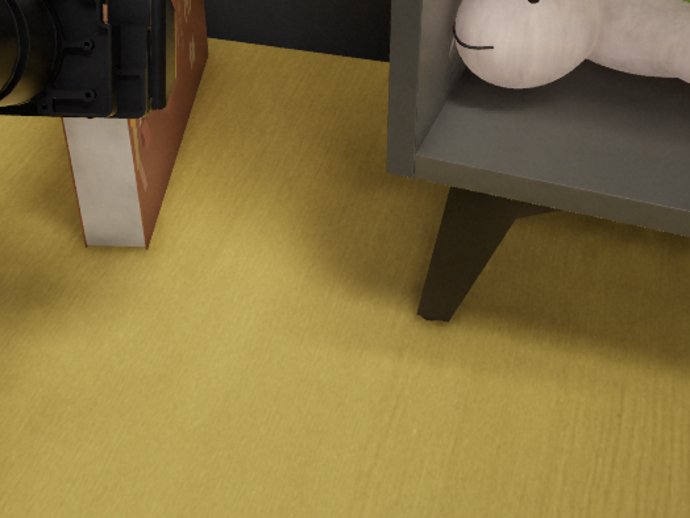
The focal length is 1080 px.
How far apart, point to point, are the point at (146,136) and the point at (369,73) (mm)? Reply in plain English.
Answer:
About 262 mm, straight-line.
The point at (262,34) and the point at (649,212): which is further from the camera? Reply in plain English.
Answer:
It would be the point at (262,34).
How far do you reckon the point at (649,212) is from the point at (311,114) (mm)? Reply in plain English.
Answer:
Approximately 377 mm.
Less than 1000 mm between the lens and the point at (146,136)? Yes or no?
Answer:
Yes
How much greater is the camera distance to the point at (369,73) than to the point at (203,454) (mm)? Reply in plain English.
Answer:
Around 322 mm deeper.
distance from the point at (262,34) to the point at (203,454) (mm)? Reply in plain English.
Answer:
That's roughly 538 mm.
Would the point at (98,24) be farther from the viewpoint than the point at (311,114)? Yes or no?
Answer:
No
